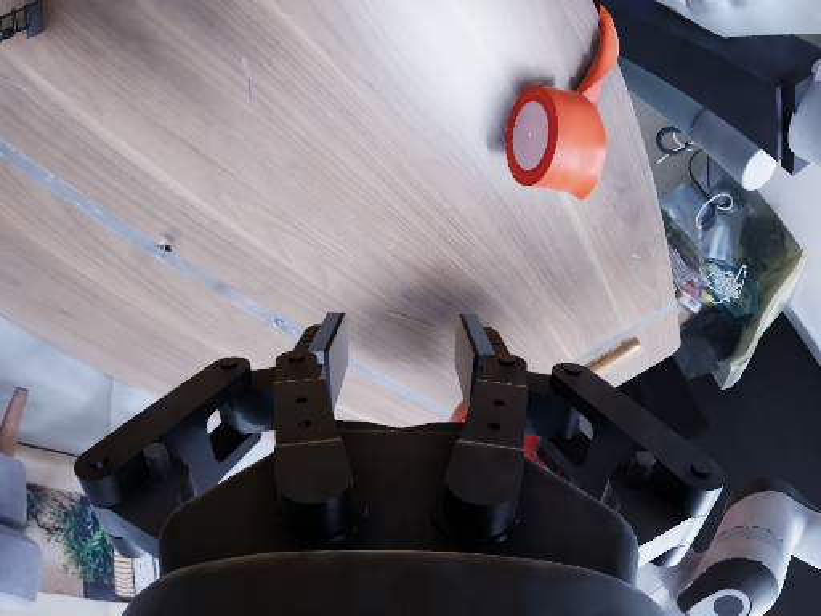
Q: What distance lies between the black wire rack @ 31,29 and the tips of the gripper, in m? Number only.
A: 0.354
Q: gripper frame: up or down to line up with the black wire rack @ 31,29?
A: up
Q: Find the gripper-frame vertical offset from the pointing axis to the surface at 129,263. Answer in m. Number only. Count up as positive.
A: -0.020
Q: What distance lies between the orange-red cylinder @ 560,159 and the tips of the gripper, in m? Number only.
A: 0.223
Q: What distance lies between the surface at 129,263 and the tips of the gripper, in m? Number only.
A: 0.381
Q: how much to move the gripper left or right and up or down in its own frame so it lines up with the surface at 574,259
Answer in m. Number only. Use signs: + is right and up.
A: (0.218, -0.050)
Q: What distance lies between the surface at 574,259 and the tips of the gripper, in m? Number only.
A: 0.426
